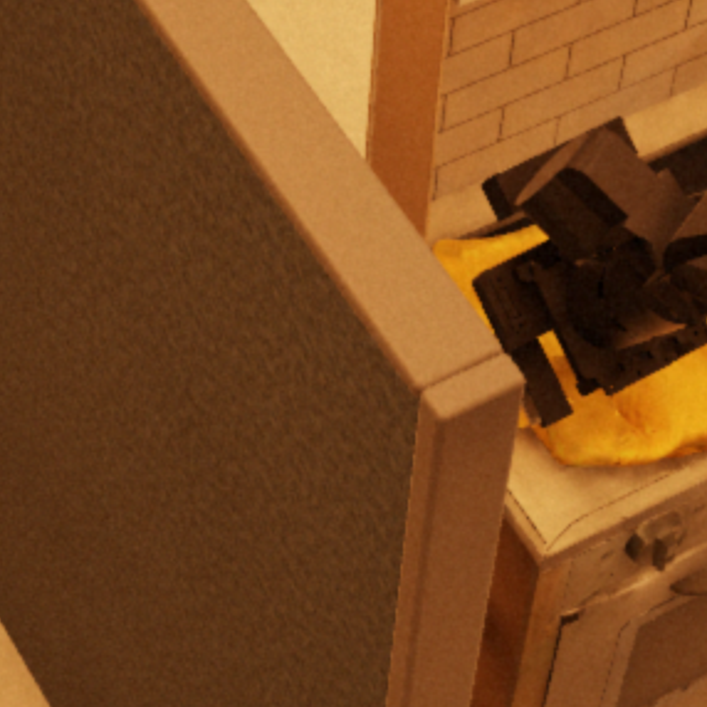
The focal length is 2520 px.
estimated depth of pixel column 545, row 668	1.75 meters
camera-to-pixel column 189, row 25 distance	1.16 meters
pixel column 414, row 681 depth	1.24 meters
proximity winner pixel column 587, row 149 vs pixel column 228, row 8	pixel column 228, row 8
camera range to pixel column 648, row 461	1.60 meters
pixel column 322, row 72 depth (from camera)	2.71 meters
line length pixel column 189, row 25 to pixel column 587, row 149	0.31 meters
